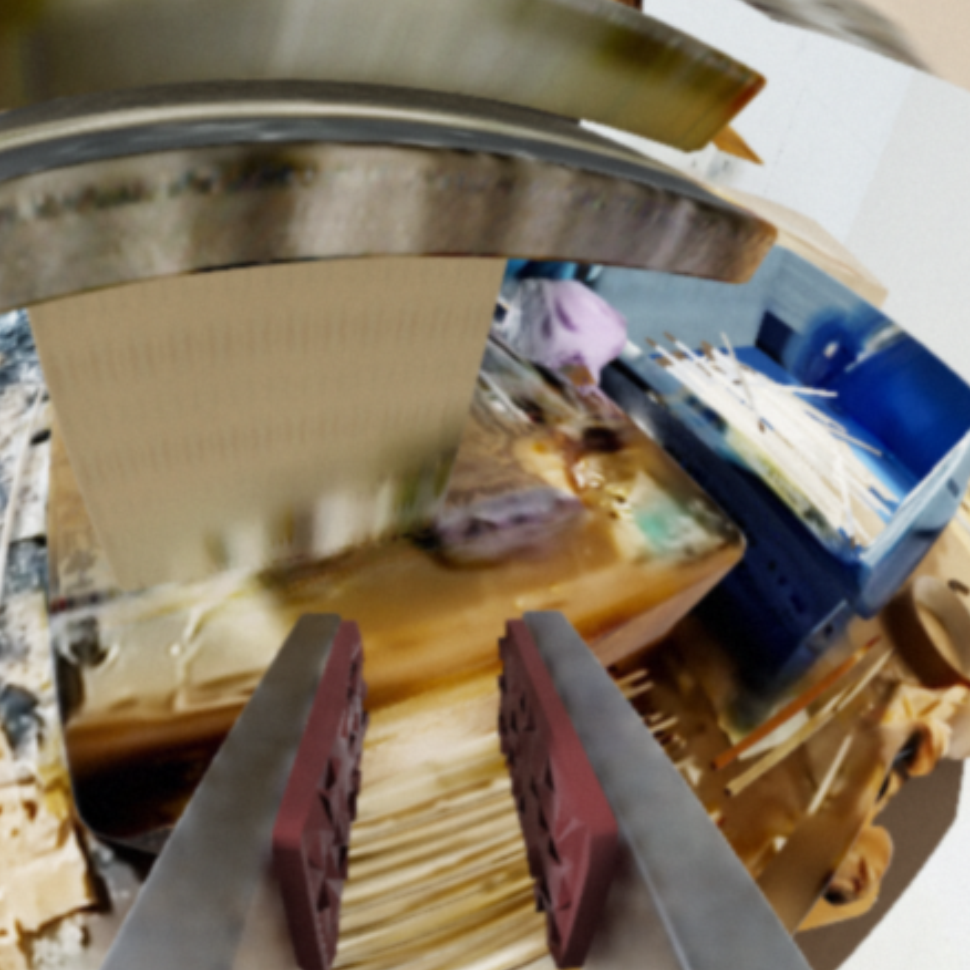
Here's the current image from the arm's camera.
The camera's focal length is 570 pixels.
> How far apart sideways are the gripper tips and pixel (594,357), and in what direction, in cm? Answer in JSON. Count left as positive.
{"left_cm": -7.7}
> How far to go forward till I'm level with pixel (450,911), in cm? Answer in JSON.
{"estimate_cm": 6.5}
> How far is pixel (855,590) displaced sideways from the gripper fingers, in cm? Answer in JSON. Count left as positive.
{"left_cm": -21.0}
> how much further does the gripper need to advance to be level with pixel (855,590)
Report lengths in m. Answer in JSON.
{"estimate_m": 0.141}
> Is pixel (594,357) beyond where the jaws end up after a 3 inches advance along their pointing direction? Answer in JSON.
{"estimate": true}
